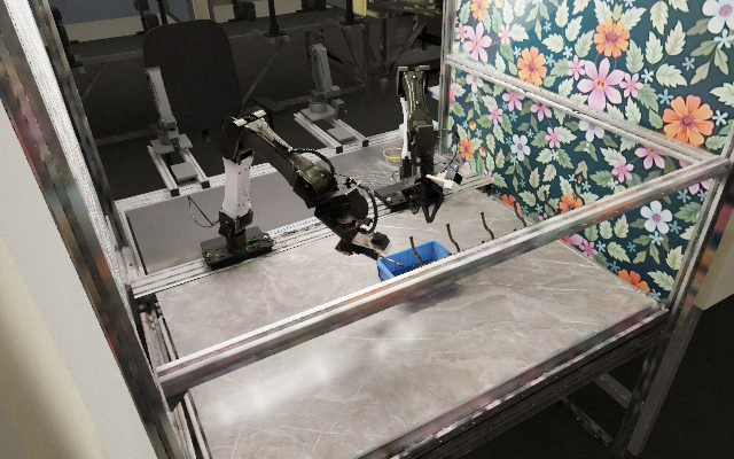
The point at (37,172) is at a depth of 0.47 m.
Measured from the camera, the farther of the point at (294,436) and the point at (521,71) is the point at (521,71).
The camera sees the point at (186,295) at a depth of 1.42 m.
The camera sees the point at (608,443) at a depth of 1.69 m.
